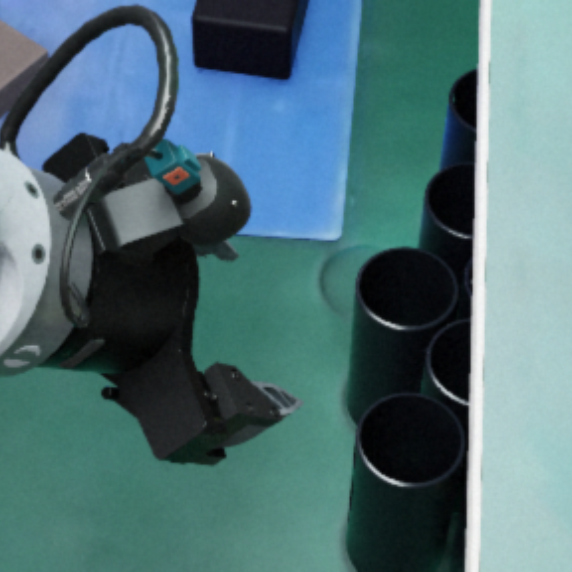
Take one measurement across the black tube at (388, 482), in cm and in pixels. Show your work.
Actual size: about 5.0 cm
Edges: (351, 479), (456, 488)
Size in the image = sqrt((456 - 351)^2 + (488 - 479)^2) = 105 px
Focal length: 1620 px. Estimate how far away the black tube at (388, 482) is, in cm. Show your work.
Distance from the camera = focal length * actual size / size in the image = 1620 * 5.0 / 105 = 77.1 cm
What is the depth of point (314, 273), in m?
0.956
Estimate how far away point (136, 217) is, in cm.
58.4
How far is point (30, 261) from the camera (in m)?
0.535
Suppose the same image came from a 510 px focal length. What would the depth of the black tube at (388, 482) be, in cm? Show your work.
Distance from the camera = focal length * actual size / size in the image = 510 * 5.0 / 105 = 24.3 cm
